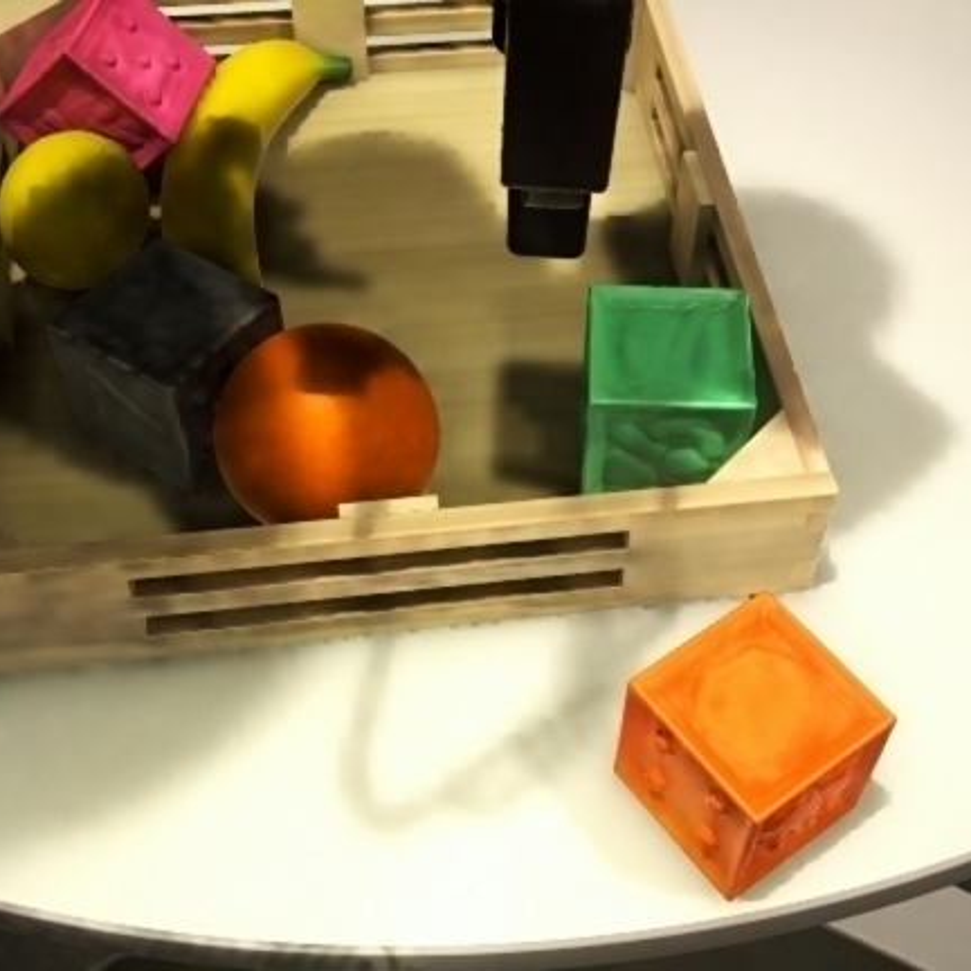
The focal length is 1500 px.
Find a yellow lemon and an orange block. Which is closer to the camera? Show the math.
Yellow lemon: at (77, 230), depth ≈ 53.9 cm
Orange block: at (747, 715), depth ≈ 41.7 cm
Comparison: 41.7 < 53.9
Closer: orange block
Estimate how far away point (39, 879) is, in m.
0.43
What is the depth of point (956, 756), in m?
0.47
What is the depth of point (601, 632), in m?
0.49
